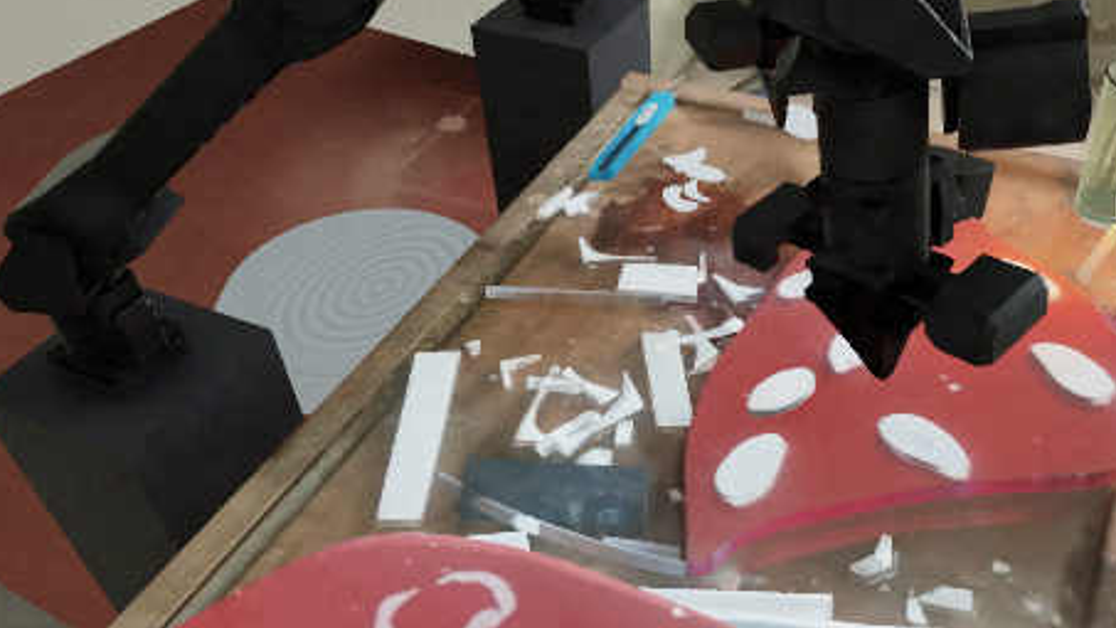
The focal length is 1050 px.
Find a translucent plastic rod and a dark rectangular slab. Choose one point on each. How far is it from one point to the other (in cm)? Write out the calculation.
Translucent plastic rod: pixel (493, 511), depth ≈ 61.0 cm
Dark rectangular slab: pixel (567, 486), depth ≈ 63.4 cm
Offset across the image ≈ 4.3 cm
Depth offset = 63.4 - 61.0 = 2.4 cm
Distance = sqrt(offset across the image^2 + depth offset^2) = sqrt(4.3^2 + 2.4^2) = 4.9 cm
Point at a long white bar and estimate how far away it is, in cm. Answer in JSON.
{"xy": [427, 407], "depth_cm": 68.7}
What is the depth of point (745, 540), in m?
0.603
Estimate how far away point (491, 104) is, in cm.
115.5
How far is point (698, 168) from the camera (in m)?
0.889
